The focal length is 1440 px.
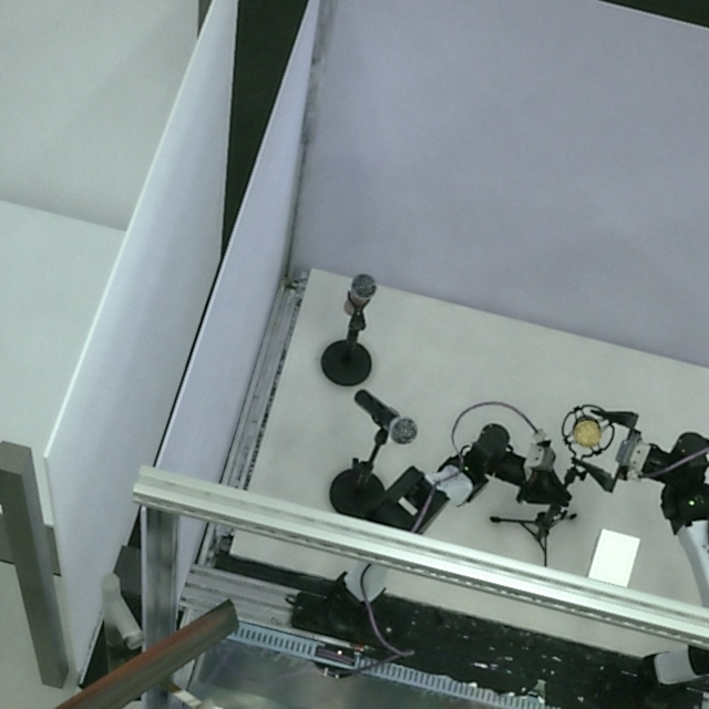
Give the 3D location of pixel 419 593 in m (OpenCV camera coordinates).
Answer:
(0.128, 0.473, 2.854)

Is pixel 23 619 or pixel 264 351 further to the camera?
pixel 264 351

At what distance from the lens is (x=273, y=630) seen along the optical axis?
9.119 ft

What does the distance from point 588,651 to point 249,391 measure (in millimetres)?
885

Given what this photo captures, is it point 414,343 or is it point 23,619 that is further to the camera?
point 414,343

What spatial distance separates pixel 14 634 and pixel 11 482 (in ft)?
3.02

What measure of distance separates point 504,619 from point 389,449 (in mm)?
426

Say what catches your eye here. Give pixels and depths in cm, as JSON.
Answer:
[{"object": "black round base stand", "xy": [345, 369], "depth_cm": 306.5}, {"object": "gold microphone", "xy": [587, 435], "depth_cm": 259.9}, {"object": "black tripod microphone stand", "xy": [542, 522], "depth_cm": 286.1}]

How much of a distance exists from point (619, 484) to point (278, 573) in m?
0.75

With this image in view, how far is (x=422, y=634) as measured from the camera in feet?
9.22

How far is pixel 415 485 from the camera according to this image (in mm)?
2493

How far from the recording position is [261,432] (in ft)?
9.89

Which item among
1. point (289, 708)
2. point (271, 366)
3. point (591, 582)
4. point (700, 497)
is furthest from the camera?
point (271, 366)

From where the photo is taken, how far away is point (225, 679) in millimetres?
2719

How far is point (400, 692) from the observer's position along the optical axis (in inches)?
108.13

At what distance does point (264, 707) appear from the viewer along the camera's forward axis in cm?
270.1

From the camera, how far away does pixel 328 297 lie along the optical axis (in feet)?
10.41

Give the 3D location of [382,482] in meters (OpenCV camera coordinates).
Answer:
(0.058, 0.263, 2.965)
